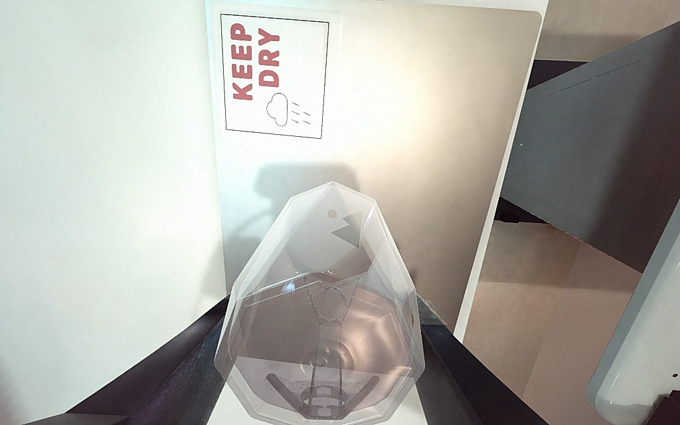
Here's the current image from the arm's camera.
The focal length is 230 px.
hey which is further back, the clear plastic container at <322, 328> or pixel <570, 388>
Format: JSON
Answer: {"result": "pixel <570, 388>"}
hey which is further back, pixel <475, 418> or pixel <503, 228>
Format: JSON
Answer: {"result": "pixel <503, 228>"}
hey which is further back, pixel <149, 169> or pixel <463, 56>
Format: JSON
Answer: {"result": "pixel <149, 169>"}
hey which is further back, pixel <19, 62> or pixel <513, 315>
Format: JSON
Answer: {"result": "pixel <513, 315>"}
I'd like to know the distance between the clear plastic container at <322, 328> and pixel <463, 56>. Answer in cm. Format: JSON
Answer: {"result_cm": 19.0}
